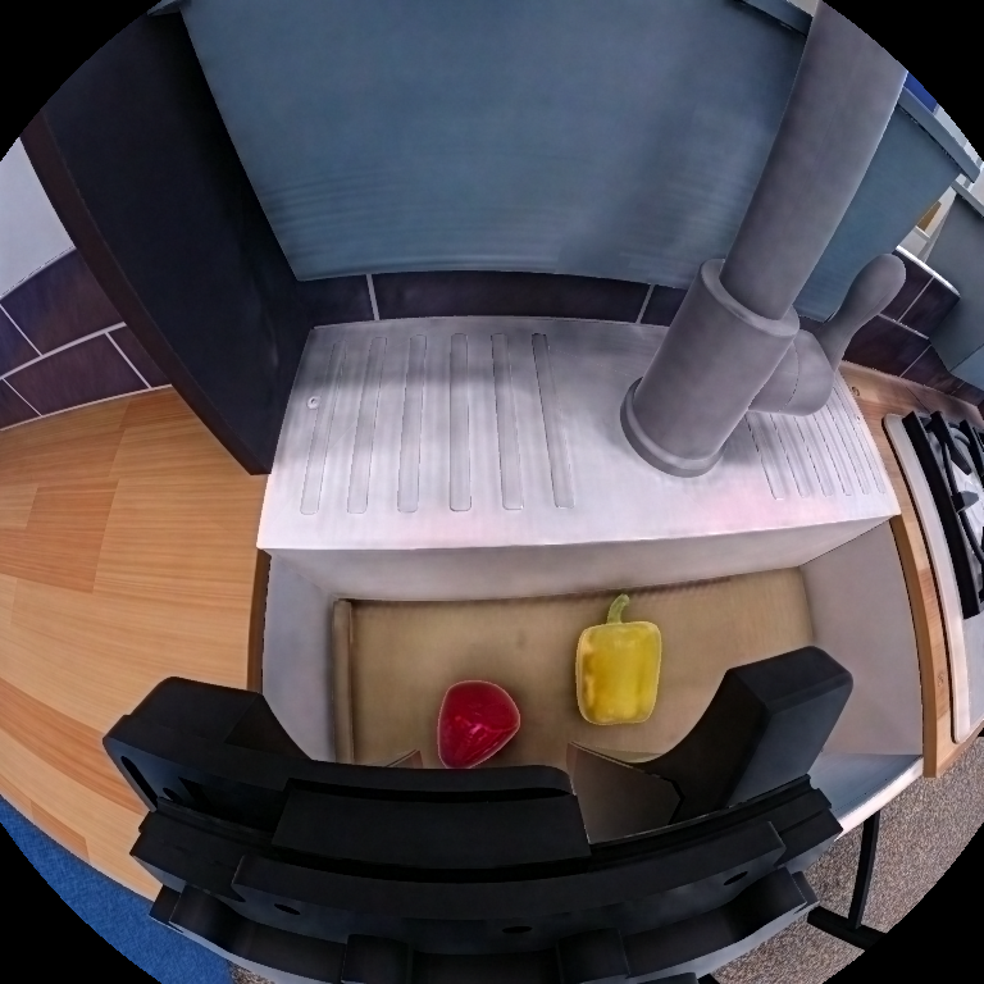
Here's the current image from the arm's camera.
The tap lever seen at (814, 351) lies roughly 19 cm from the fingertips.
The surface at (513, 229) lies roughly 19 cm from the fingertips.
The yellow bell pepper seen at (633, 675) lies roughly 7 cm from the fingertips.
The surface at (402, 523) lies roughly 10 cm from the fingertips.
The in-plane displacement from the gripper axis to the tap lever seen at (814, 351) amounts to 12 cm right and 15 cm up.
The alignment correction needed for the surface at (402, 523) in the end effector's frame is 3 cm left and 9 cm up.
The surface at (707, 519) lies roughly 12 cm from the fingertips.
